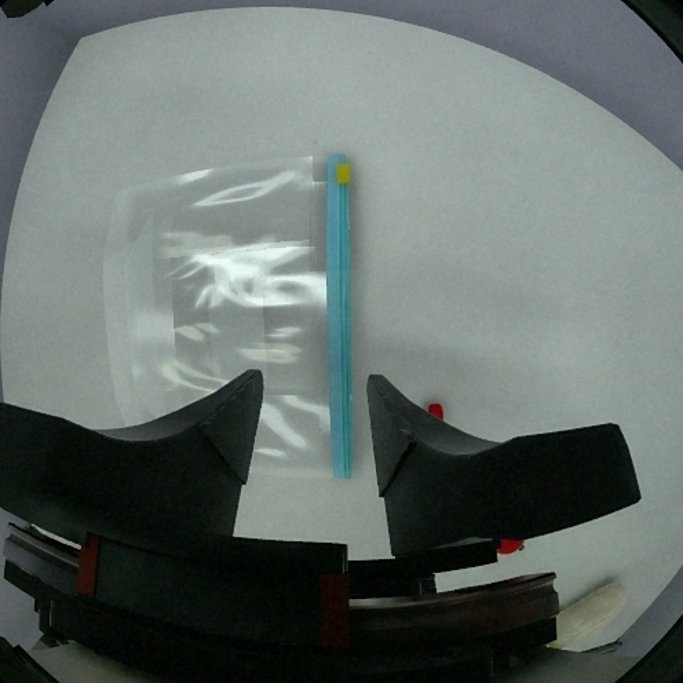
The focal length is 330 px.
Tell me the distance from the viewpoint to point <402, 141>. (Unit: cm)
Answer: 20.2cm
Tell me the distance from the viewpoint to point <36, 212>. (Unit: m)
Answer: 0.225m
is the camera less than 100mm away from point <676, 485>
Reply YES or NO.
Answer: NO
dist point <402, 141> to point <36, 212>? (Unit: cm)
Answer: 37.0cm
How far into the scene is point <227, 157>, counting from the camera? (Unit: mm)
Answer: 211mm
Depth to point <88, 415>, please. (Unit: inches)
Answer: 10.0in
